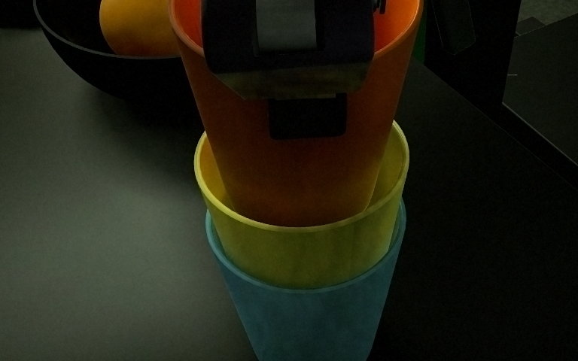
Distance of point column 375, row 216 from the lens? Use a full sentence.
In camera coordinates, point column 375, row 216 has a depth of 26.6 cm.
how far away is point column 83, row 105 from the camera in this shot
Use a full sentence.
Point column 83, row 105 has a depth from the camera of 49.7 cm.
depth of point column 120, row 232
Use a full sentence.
By my estimate, point column 120, row 232 is 41.8 cm from the camera.
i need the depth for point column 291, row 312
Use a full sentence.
In camera coordinates, point column 291, row 312 has a depth of 29.1 cm.
